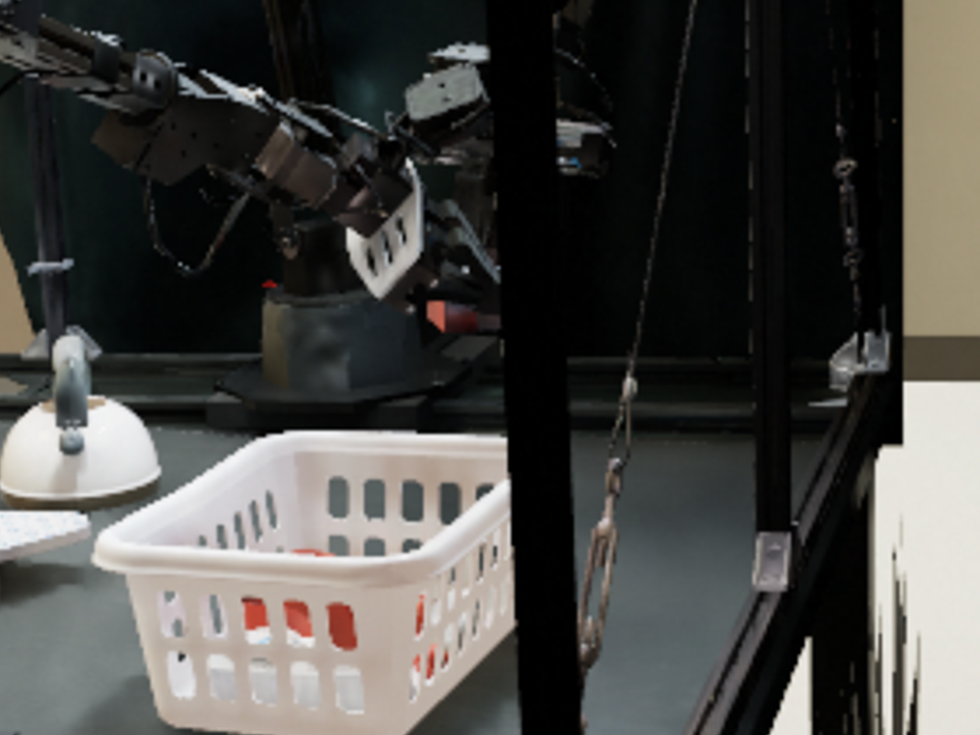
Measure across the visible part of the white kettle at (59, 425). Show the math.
True size ≈ 9.8 cm
Opposite edges: (14, 425), (143, 425)
Size in pixels = 143 - 14 = 129 px
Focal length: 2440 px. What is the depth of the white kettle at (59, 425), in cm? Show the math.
Distance from the camera = focal length × true size / size in pixels = 2440 × 9.8 / 129 = 185.4 cm
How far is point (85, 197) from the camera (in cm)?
227.6
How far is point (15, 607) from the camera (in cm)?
161.2
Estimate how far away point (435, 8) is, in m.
2.218
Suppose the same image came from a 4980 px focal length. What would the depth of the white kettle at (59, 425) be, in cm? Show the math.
Distance from the camera = focal length × true size / size in pixels = 4980 × 9.8 / 129 = 378.3 cm
